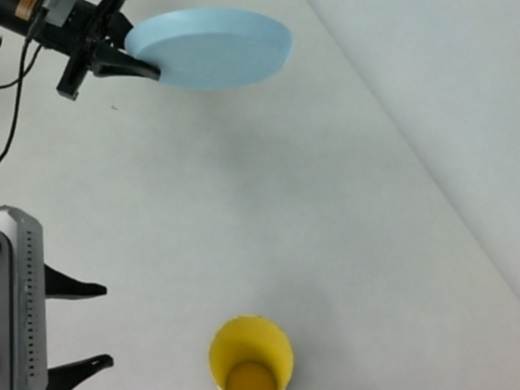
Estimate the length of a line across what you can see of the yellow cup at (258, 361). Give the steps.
Real size ≈ 8.0 cm
Edge pixels: (215, 384), (291, 344)
Size in the image = √((291 − 215)² + (384 − 344)²) = 86 px
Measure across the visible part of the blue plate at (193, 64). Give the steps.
Real size ≈ 17.4 cm
Edge pixels: (125, 48), (293, 48)
Size in the image = 293 − 125 = 168 px
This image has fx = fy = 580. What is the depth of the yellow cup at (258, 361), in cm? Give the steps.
Distance = focal length × real size / size in the image = 580 × 8.0 / 86 = 54.0 cm
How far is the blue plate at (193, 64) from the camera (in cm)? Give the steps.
Distance = focal length × real size / size in the image = 580 × 17.4 / 168 = 60.1 cm
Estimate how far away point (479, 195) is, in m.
0.630
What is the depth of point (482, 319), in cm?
59.9
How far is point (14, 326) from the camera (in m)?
0.246
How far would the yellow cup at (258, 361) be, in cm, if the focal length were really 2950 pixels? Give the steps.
Distance = focal length × real size / size in the image = 2950 × 8.0 / 86 = 274.4 cm
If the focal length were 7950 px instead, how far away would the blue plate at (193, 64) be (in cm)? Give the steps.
Distance = focal length × real size / size in the image = 7950 × 17.4 / 168 = 823.4 cm
